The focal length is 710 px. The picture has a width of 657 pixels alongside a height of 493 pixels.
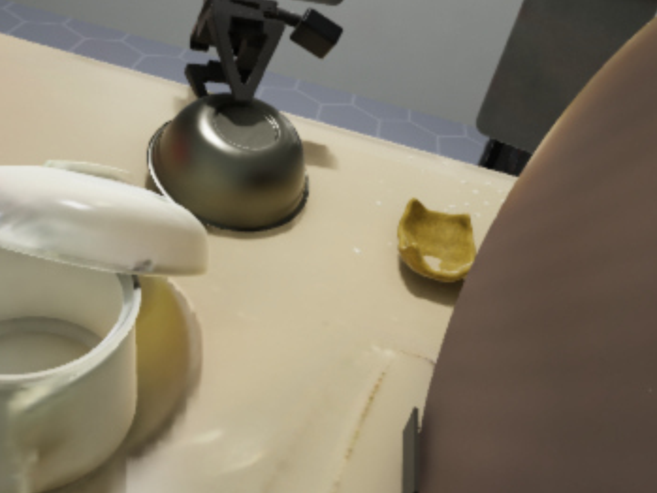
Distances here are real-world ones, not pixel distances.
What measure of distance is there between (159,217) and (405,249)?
0.249 meters

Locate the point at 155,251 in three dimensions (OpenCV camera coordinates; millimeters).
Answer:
(-99, 2, 408)

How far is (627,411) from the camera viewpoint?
0.269 m

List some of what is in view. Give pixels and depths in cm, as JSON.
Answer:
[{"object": "yellow sponge", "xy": [415, 230], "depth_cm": 65.9}, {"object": "bowl", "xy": [198, 168], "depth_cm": 58.9}, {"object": "white cooker lid", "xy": [14, 211], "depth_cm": 38.4}]

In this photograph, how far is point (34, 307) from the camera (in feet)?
1.530

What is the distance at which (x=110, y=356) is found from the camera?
14.85 inches

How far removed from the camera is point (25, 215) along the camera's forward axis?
0.383 metres

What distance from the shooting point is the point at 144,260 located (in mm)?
403

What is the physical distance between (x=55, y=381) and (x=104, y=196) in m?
0.109

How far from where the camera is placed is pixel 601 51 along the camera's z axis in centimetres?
94.5

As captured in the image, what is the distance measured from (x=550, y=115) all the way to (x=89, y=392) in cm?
82.5

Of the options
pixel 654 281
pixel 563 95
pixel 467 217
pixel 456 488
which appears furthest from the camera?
pixel 563 95

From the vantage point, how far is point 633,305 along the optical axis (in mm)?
297

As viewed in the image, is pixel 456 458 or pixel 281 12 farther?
pixel 281 12

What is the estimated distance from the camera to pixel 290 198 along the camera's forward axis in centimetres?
63.3

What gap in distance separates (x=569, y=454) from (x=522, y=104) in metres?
0.805

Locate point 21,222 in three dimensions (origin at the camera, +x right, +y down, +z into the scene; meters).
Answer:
(-0.165, -0.013, 0.382)

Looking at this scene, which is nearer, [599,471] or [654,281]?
[599,471]
